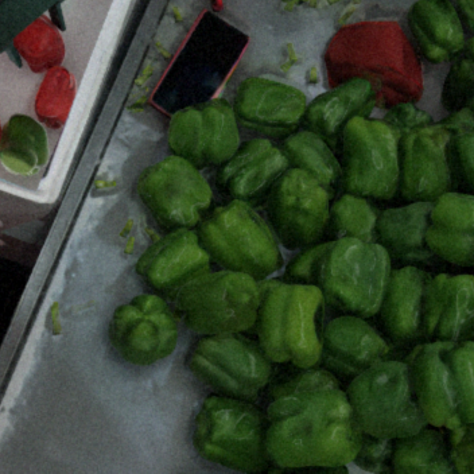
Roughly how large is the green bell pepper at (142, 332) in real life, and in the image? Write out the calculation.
Real size ≈ 7.7 cm
Edge pixels: (128, 303), (157, 360)
Size in the image = √((157 - 128)² + (360 - 303)²) = 64 px
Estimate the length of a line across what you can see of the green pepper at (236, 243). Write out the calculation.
Real size ≈ 7.9 cm
Edge pixels: (214, 260), (265, 222)
Size in the image = √((265 - 214)² + (260 - 222)²) = 64 px
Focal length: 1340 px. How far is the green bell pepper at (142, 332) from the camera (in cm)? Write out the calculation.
Depth = focal length × real size / size in the image = 1340 × 7.7 / 64 = 161.2 cm
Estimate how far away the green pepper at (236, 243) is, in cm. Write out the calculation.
Depth = focal length × real size / size in the image = 1340 × 7.9 / 64 = 165.4 cm
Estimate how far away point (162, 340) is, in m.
1.598
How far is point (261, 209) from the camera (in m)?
1.747
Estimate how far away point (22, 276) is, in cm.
206.3
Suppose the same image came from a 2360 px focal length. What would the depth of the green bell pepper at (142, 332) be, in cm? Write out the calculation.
Depth = focal length × real size / size in the image = 2360 × 7.7 / 64 = 283.9 cm
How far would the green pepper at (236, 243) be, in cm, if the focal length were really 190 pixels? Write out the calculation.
Depth = focal length × real size / size in the image = 190 × 7.9 / 64 = 23.5 cm
